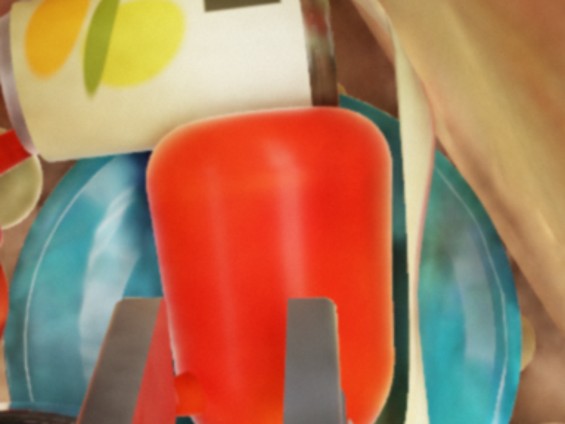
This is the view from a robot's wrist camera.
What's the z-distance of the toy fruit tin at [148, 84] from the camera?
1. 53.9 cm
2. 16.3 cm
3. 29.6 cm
2. 16.3 cm
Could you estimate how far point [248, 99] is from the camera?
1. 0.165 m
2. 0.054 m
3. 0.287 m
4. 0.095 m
1. 0.165 m
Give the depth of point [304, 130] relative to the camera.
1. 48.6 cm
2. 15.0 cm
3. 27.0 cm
2. 15.0 cm
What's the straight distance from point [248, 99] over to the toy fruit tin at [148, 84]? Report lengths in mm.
17 mm
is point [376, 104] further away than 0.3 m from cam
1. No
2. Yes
1. No
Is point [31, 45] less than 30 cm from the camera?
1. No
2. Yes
2. Yes
